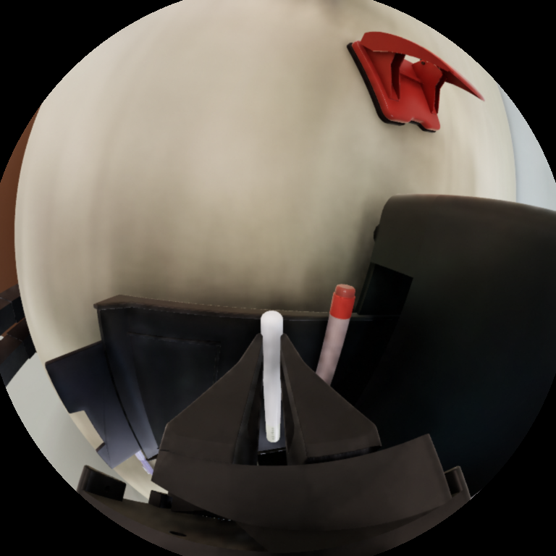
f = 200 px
1. How far do you reckon the red hole punch near x=417, y=95 is from pixel x=182, y=313? I need it in centimeters. Format: JSON
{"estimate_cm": 27.7}
2. Please report the distance between the lens and the red hole punch near x=417, y=95. I need it in centimeters. Format: JSON
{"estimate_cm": 10.9}
3. Estimate how far from the lens pixel x=74, y=285 is. I need it in centimeters. Format: JSON
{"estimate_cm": 9.1}
4. what is distance of pixel x=145, y=253 to the camera
I need it in centimeters. Format: JSON
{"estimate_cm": 10.5}
5. Depth reading at pixel x=469, y=236? I need it in centimeters. Format: JSON
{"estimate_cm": 6.1}
6. Give me the depth of pixel x=182, y=313. I need it in centimeters. Format: JSON
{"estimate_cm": 9.1}
7. At what distance from the camera does pixel x=223, y=206 appear? I need it in centimeters. Format: JSON
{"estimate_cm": 11.3}
